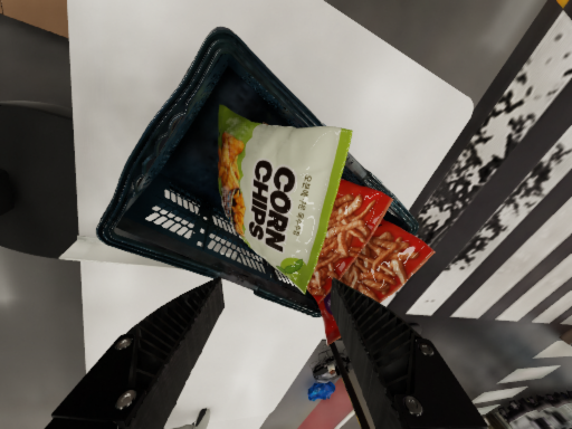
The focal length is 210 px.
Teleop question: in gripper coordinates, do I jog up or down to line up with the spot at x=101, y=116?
In the gripper's own frame, the vertical direction toward the spot at x=101, y=116 is up.

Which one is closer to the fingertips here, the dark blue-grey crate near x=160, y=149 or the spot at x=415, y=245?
The dark blue-grey crate near x=160, y=149 is nearer.

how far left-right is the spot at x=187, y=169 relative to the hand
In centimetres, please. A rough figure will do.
Estimate: 15 cm left.

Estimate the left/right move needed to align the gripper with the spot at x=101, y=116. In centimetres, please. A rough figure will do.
About 24 cm left, I think.

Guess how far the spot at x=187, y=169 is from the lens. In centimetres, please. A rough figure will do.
About 33 cm from the camera.

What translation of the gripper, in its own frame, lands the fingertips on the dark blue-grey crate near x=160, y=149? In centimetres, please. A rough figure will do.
Shift 10 cm left, 9 cm up and 5 cm forward.

